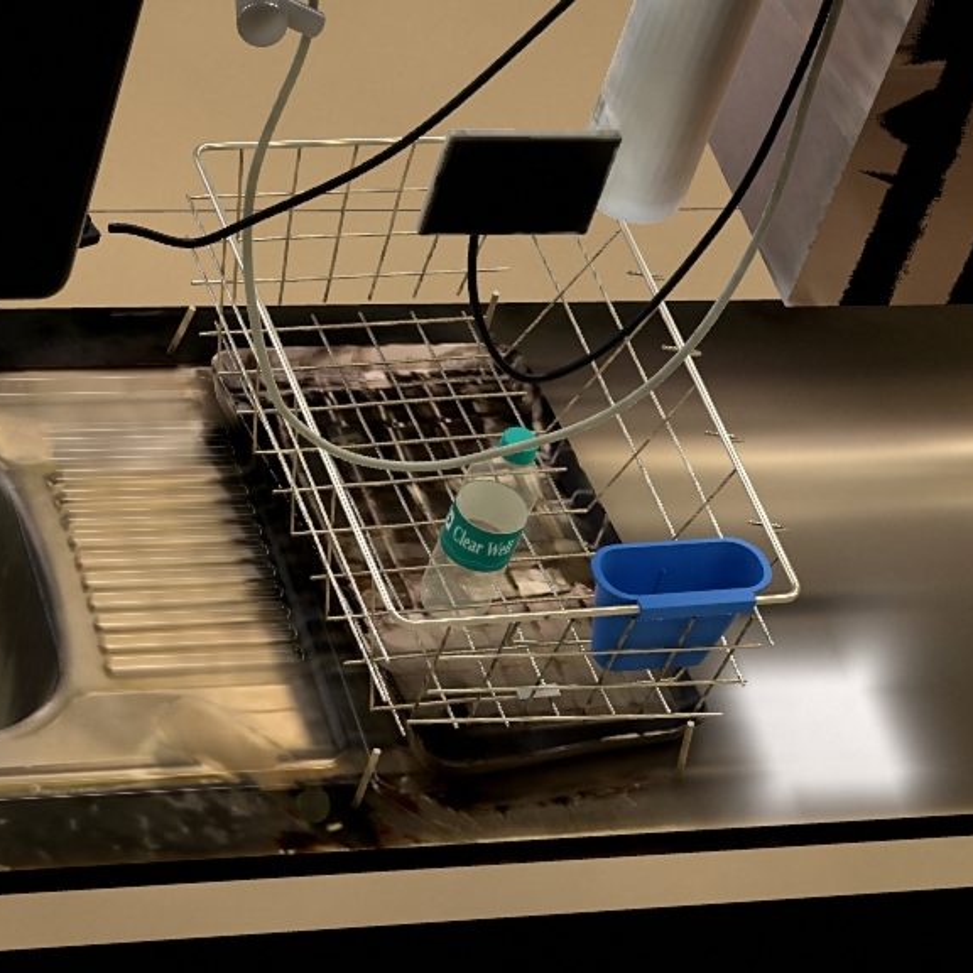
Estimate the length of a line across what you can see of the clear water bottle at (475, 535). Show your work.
Actual size ~ 6.0 cm
Opposite edges: (444, 522), (514, 552)
Size in the image = sqrt((514 - 444)**2 + (552 - 522)**2) = 76 px
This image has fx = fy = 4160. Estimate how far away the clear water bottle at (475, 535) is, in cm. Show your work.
Distance from the camera = focal length * actual size / size in the image = 4160 * 6.0 / 76 = 328.4 cm
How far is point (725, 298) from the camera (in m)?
2.920
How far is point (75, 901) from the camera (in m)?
4.289
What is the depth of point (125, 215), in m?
5.056
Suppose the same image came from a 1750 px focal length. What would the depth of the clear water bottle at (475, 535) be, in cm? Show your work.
Distance from the camera = focal length * actual size / size in the image = 1750 * 6.0 / 76 = 138.2 cm
